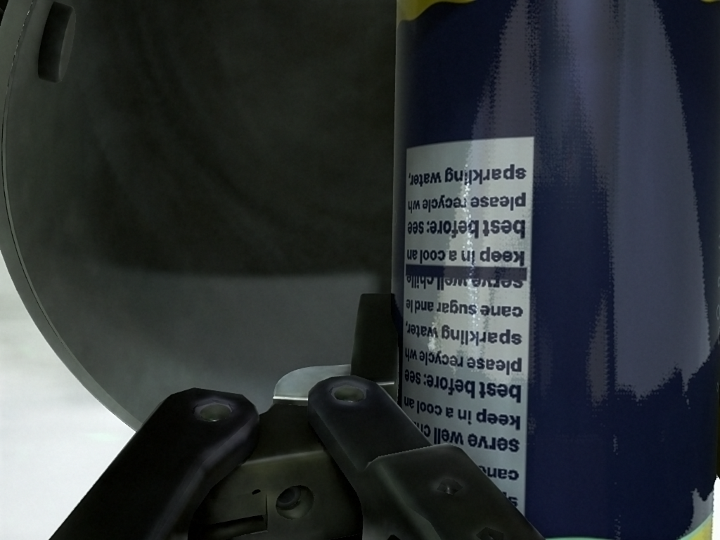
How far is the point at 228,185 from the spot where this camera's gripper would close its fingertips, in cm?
9.0

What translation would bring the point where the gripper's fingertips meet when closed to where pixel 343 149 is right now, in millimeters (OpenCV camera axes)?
(-38, -45, 45)

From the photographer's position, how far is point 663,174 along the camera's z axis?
126mm

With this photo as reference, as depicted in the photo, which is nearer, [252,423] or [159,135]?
[252,423]

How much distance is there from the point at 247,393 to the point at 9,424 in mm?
156

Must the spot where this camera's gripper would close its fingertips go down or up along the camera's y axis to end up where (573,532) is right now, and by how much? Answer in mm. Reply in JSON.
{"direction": "down", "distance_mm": 24}

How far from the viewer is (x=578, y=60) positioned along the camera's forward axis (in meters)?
0.123

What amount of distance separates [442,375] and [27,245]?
0.222 ft

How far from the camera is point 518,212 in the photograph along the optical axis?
126 mm

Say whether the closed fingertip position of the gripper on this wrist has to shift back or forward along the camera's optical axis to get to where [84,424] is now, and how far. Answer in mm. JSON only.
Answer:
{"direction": "forward", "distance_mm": 136}

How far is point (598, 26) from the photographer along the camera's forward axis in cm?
12.3

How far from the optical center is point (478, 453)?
0.130 metres

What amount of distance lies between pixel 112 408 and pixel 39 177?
0.044m

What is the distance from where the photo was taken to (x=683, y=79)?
0.126 m

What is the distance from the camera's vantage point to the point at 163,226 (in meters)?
0.196

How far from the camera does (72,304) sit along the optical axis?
0.488 feet

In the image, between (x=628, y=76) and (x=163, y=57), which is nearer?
(x=628, y=76)

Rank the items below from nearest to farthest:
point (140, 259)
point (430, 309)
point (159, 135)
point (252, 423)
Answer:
point (252, 423) → point (430, 309) → point (140, 259) → point (159, 135)

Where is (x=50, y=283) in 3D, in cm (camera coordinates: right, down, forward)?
(-5.1, 0.2, 14.1)

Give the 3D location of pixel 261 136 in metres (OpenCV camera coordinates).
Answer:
(-0.024, -0.033, 0.213)

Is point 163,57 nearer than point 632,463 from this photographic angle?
No

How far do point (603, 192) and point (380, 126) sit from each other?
97 mm

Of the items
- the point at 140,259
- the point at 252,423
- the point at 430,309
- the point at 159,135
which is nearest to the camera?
the point at 252,423

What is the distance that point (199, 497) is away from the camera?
104 mm

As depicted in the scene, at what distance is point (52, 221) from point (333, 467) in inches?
2.57

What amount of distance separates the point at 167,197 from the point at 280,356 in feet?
0.152

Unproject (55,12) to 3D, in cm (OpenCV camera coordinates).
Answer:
(-4.6, -3.9, 12.8)
